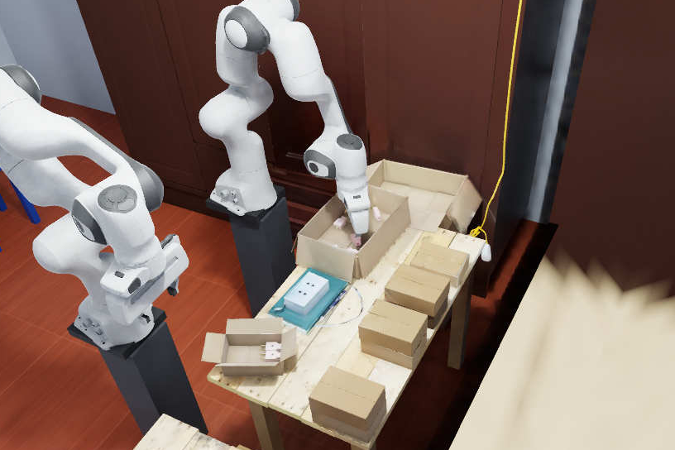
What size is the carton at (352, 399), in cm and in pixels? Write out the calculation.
Physical size ≈ 15.4 cm
Edges: (316, 385), (379, 410)
Size in pixels = √((379 − 316)² + (410 − 385)²) = 68 px
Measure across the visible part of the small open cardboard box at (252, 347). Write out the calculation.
Physical size ≈ 23.5 cm
Edges: (204, 347), (296, 347)
Size in pixels = 296 − 204 = 92 px
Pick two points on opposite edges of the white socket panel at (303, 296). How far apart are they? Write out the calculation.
Physical size ≈ 12.6 cm
Edges: (291, 310), (321, 277)
Size in pixels = √((321 − 291)² + (310 − 277)²) = 45 px
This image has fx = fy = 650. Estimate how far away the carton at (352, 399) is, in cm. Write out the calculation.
Distance = focal length × physical size / size in pixels = 650 × 15.4 / 68 = 147.2 cm
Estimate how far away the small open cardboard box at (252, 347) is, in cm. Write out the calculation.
Distance = focal length × physical size / size in pixels = 650 × 23.5 / 92 = 166.0 cm
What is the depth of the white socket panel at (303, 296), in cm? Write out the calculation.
Distance = focal length × physical size / size in pixels = 650 × 12.6 / 45 = 182.0 cm
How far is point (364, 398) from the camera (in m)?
1.443
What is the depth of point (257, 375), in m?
1.636
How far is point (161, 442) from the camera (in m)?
1.514
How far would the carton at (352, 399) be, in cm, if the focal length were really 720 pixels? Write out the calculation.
Distance = focal length × physical size / size in pixels = 720 × 15.4 / 68 = 163.1 cm
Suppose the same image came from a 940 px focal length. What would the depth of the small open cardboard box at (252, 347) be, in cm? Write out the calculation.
Distance = focal length × physical size / size in pixels = 940 × 23.5 / 92 = 240.1 cm
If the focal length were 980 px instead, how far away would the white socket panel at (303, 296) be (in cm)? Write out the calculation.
Distance = focal length × physical size / size in pixels = 980 × 12.6 / 45 = 274.4 cm
